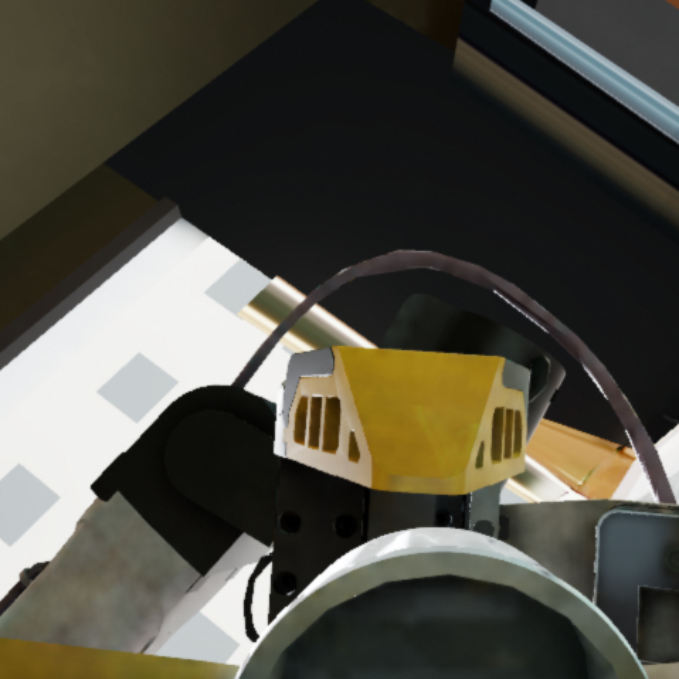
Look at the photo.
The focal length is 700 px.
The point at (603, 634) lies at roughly 2.6 in from the camera.
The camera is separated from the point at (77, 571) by 11.0 in.
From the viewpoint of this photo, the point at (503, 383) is 5.5 in away.
